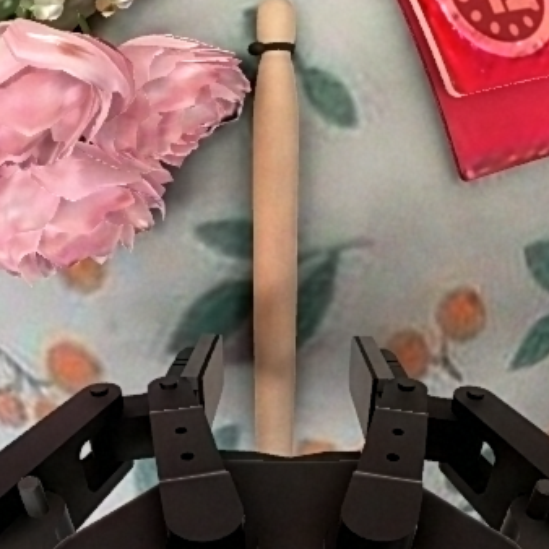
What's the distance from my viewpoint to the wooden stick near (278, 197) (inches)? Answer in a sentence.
The distance from the camera to the wooden stick near (278, 197) is 5.5 inches.
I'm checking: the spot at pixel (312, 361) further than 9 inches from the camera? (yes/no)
No
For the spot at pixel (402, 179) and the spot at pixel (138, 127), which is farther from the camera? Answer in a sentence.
Between the spot at pixel (402, 179) and the spot at pixel (138, 127), the more distant from the lens is the spot at pixel (402, 179).
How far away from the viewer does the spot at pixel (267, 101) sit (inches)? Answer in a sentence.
The estimated depth of the spot at pixel (267, 101) from the camera is 5.3 inches.
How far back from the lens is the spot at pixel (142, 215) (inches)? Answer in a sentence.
Relative to the camera, the spot at pixel (142, 215) sits at a depth of 5.0 inches.
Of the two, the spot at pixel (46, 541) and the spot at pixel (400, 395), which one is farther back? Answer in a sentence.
Of the spot at pixel (46, 541) and the spot at pixel (400, 395), the more remote from the camera is the spot at pixel (400, 395).
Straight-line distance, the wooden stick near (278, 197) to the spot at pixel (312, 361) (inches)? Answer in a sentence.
The straight-line distance between the wooden stick near (278, 197) and the spot at pixel (312, 361) is 2.7 inches.
